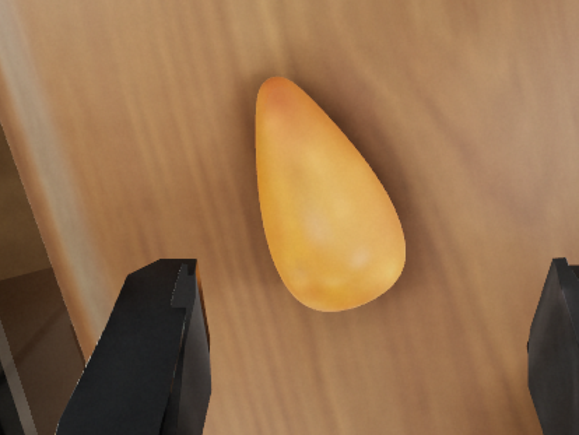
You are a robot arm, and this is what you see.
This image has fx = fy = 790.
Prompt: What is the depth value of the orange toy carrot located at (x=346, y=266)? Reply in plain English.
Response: Estimated at 0.176 m.

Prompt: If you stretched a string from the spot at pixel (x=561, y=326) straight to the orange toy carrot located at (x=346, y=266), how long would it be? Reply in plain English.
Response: Roughly 0.071 m in a straight line.

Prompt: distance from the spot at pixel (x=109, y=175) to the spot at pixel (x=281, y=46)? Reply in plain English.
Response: The distance is about 0.055 m.

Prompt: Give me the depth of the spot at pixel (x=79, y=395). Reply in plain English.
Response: Estimated at 0.099 m.

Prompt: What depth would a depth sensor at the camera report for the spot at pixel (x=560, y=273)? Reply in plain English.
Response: Somewhere near 0.113 m.

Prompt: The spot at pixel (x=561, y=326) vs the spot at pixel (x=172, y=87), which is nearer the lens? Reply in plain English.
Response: The spot at pixel (x=561, y=326).

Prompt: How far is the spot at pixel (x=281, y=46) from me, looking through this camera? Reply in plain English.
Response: 0.198 m.

